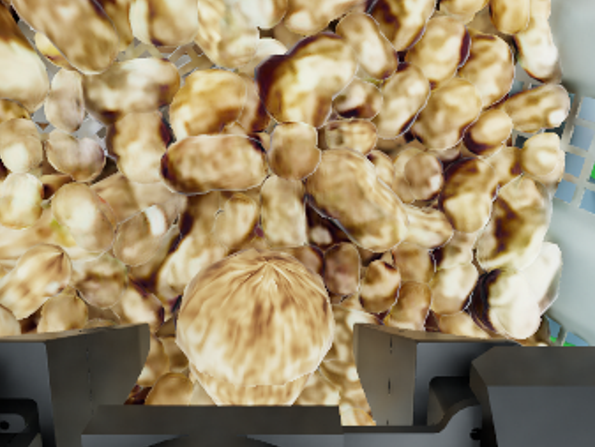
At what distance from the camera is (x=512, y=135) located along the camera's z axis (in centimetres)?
33.4

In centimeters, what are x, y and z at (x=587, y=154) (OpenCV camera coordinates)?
(14.7, -3.5, 29.2)

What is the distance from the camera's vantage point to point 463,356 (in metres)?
0.141

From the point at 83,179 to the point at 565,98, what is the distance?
0.239 m

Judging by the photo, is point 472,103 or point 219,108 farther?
point 472,103

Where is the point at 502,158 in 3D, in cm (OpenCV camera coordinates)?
(10.5, -3.4, 29.5)

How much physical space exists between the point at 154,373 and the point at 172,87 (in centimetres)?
12.5

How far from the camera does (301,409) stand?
11.4 cm

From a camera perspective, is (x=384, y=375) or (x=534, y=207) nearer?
(x=384, y=375)

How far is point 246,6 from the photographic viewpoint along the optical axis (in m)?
0.240

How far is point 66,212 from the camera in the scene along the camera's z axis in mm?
235

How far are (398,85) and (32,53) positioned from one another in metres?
0.164

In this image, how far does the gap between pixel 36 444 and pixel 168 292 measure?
0.157 metres

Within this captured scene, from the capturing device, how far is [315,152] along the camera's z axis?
9.68 inches

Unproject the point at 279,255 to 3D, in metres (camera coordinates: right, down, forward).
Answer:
(-0.007, 0.012, 0.225)

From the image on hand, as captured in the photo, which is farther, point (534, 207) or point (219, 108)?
point (534, 207)

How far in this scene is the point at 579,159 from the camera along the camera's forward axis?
0.642 meters

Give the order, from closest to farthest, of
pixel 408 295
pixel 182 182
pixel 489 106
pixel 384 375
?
1. pixel 384 375
2. pixel 182 182
3. pixel 408 295
4. pixel 489 106

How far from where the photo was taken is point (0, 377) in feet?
0.461

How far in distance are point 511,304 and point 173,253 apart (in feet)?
0.550

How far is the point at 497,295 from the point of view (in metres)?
0.282

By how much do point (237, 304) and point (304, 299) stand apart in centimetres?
2.5

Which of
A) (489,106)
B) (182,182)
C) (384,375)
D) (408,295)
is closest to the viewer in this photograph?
(384,375)
